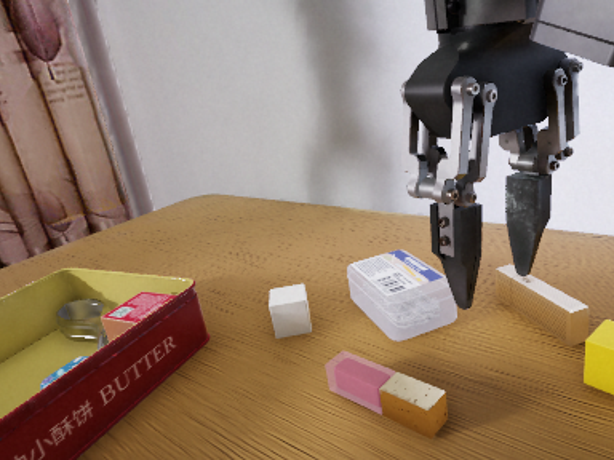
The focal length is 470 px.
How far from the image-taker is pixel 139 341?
34.8cm

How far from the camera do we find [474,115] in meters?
0.203

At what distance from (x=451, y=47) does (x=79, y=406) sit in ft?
0.986

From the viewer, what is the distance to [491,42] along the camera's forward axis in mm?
198

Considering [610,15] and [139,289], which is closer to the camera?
[610,15]

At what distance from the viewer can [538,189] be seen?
0.808 feet

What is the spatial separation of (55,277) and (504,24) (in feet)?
1.490

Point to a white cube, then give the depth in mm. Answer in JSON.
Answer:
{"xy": [288, 309], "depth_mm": 388}

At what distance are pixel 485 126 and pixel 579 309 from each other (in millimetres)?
185

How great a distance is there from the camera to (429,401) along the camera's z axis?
0.878ft

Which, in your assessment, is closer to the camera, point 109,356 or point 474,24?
point 474,24

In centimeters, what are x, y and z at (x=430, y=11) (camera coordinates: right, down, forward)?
(5.4, -9.4, 20.2)

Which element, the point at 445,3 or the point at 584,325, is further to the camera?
the point at 584,325

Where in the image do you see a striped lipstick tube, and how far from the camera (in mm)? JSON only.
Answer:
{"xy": [533, 291], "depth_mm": 346}

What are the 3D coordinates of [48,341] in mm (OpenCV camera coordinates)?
(-242, 105, 460)

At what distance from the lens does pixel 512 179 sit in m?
0.258

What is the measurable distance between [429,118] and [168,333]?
0.857 ft

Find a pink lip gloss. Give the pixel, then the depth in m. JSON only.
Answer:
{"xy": [387, 400], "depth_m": 0.283}

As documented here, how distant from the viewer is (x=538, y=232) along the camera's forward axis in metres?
0.256

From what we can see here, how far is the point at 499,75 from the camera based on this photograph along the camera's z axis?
8.20 inches
